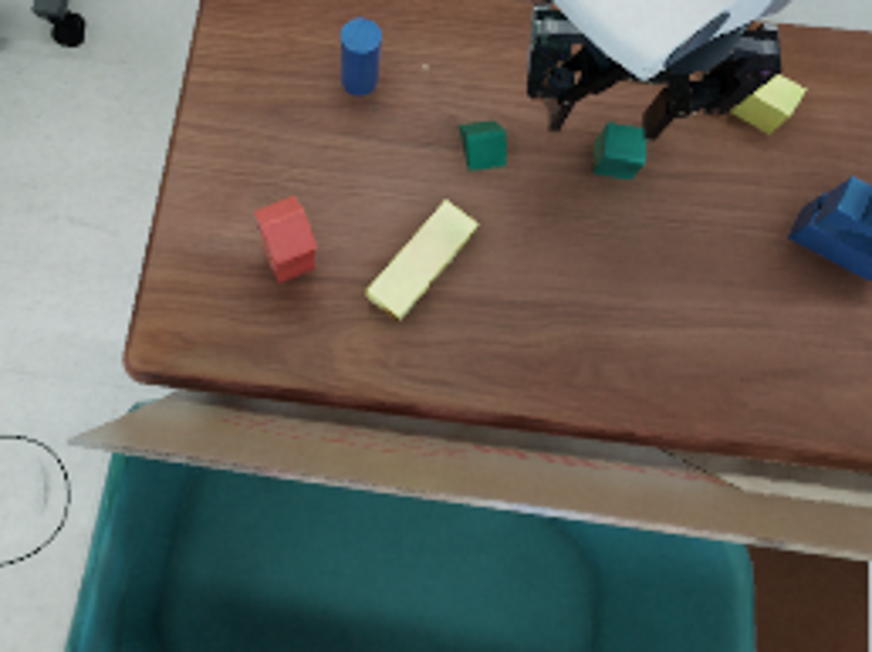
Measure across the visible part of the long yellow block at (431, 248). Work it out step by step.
True span ≈ 9.0 cm
Endpoints: (382, 307), (462, 212)
Apparent span = sqrt((462 - 382)^2 + (307 - 212)^2) = 124 px
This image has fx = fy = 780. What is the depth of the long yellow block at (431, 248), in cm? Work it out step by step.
Distance from the camera = focal length * true span / apparent span = 780 * 9.0 / 124 = 56.6 cm
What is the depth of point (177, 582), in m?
0.615
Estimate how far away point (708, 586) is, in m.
0.476
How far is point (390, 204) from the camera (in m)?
0.581
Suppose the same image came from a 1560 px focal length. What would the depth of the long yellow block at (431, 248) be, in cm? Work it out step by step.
Distance from the camera = focal length * true span / apparent span = 1560 * 9.0 / 124 = 113.2 cm
